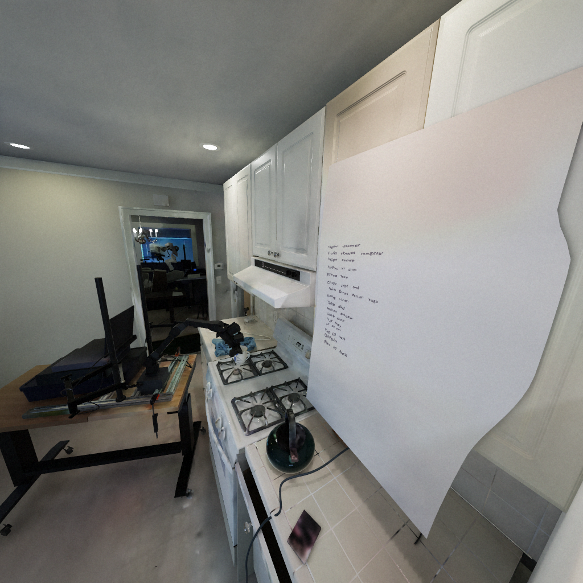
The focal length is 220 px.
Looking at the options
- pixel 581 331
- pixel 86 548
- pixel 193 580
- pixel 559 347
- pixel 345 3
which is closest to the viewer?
pixel 581 331

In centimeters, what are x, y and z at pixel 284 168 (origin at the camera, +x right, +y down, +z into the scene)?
(-3.5, -59.9, 105.9)

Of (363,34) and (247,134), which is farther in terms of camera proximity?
(247,134)

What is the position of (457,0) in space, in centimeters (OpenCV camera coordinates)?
(44.5, -78.0, 58.4)

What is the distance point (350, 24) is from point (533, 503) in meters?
1.512

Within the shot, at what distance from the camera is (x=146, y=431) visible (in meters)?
2.054

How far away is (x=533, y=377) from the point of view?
0.374 meters

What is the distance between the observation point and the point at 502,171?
38.7 cm

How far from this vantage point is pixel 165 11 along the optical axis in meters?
0.636

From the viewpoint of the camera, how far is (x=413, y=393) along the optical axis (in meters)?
0.560

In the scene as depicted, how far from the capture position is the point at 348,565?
0.621 metres

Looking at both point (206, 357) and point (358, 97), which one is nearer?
point (358, 97)

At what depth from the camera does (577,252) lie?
1.098 ft

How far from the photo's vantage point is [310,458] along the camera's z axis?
2.812 ft

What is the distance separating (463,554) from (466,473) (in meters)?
0.216

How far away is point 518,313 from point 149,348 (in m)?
2.045

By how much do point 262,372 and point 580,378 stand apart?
143.8 cm
